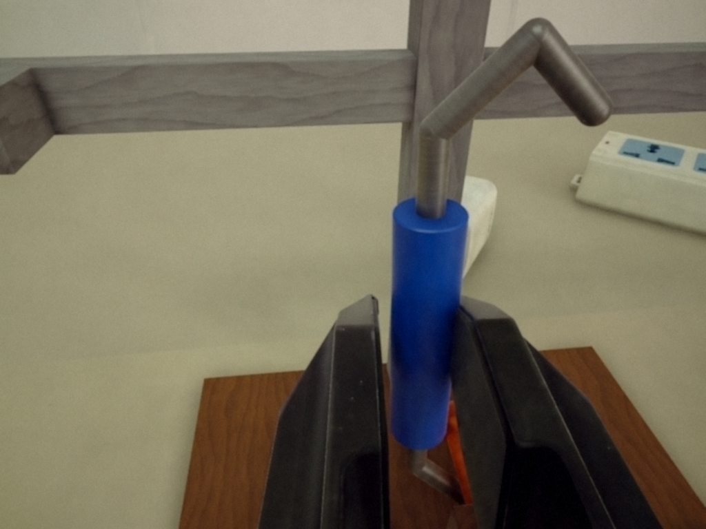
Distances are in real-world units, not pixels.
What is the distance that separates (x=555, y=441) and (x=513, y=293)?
199 mm

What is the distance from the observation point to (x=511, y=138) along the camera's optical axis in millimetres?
415

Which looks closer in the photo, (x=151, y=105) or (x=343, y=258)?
(x=151, y=105)

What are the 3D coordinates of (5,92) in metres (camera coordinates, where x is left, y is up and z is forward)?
(0.071, 0.035, 0.101)

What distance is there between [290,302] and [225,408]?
0.07 metres

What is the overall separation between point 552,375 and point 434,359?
2.5 cm

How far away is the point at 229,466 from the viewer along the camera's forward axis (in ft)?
0.53

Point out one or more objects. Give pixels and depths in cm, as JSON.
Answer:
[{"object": "power strip", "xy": [648, 187], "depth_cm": 29.2}, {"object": "hook", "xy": [418, 273], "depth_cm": 8.4}]

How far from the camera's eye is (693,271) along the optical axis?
0.858 ft

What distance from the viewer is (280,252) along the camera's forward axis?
276 millimetres

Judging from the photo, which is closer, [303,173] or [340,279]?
[340,279]

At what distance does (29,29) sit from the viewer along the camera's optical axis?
506 mm

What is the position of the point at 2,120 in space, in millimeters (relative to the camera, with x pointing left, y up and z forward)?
(70, 29, 99)

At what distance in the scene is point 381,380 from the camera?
68mm

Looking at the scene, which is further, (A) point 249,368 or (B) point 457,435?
(A) point 249,368

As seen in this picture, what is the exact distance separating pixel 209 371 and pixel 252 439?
0.04m

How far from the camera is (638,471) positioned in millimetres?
162

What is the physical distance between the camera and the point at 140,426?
18.3 cm
